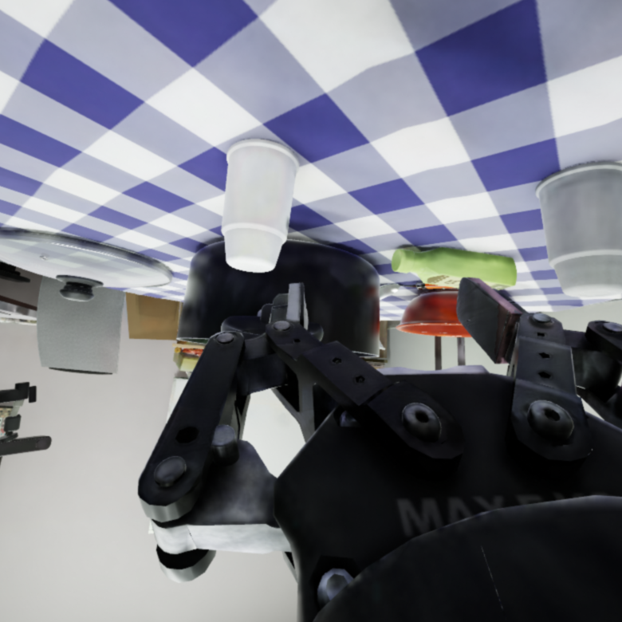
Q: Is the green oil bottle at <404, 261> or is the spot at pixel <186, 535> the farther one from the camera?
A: The green oil bottle at <404, 261>.
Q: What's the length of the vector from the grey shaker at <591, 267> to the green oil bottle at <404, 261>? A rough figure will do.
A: About 16 centimeters.
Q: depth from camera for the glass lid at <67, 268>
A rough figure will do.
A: About 44 centimeters.
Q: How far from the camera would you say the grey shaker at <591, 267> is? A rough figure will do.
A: About 19 centimeters.
